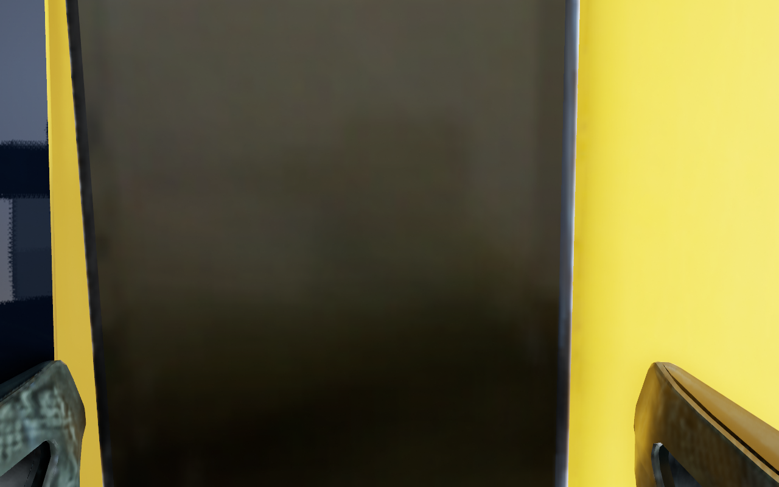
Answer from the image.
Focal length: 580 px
From the fingertips, the distance to the surface at x=101, y=97 comes to 6.1 cm.
The gap from the gripper tips to the surface at x=342, y=19 is around 5.9 cm.
The horizontal offset in the image from the tool tip to the surface at x=162, y=162 is 3.0 cm left.
Along where the gripper points, the separation between its tips and the surface at x=162, y=162 is 1.8 cm.
